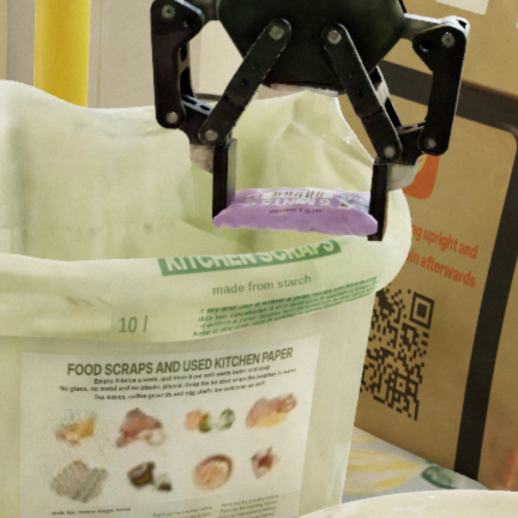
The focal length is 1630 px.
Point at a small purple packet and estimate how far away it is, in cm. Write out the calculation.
Pixel: (314, 212)
Opposite edges: (229, 205), (367, 214)
Size in the image = √((367 - 229)² + (214 - 205)²) = 138 px
Physical size ≈ 6.5 cm
Depth = focal length · physical size / size in the image = 1630 · 6.5 / 138 = 76.8 cm
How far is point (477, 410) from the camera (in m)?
1.067
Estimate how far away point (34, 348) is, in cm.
80.7
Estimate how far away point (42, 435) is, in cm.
82.5
